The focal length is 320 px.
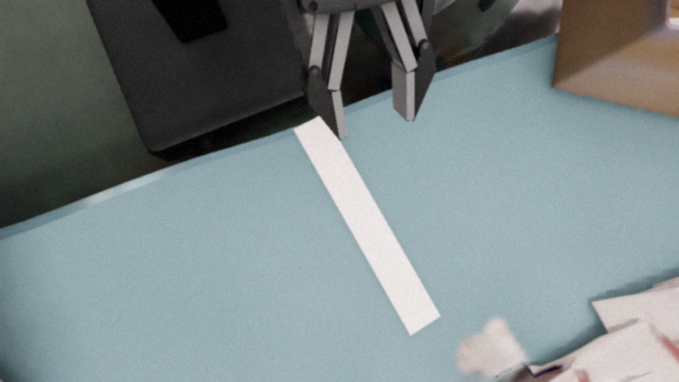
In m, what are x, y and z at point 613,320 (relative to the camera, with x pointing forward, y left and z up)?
(0.318, -0.269, -0.127)

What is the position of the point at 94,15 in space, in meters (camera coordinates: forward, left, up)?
(0.947, 0.718, 0.514)

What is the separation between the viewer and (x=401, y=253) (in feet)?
1.045

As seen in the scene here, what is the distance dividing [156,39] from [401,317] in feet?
3.408

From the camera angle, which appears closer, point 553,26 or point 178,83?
point 553,26

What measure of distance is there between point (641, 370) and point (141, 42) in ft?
4.028

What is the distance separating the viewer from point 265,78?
96.4cm

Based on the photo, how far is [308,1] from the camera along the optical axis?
0.548 ft

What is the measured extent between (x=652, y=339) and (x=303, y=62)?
0.394 metres

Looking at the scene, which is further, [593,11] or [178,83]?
[178,83]

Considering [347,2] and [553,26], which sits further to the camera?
[553,26]

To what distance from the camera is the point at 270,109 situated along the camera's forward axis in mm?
971

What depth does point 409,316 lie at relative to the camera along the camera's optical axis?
312 mm

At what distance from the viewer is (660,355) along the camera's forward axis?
0.295 m

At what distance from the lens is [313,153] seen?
322 mm

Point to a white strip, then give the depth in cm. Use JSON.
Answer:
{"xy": [345, 187], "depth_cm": 32.1}

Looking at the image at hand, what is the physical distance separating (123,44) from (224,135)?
377 mm

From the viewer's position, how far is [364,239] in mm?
317
